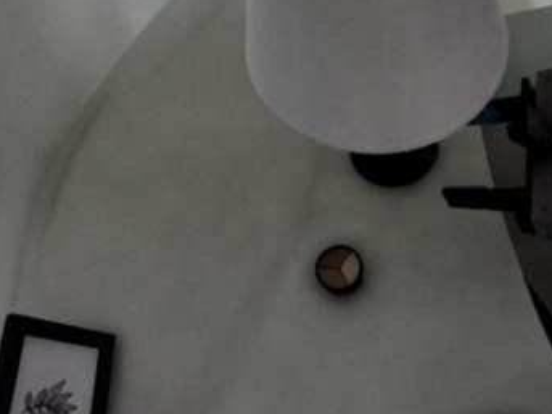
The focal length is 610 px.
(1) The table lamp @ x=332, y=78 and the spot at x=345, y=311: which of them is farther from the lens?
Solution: spot at x=345, y=311
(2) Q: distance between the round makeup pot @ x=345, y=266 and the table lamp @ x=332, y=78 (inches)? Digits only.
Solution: 10.3
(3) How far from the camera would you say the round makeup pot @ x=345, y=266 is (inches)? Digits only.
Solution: 25.0
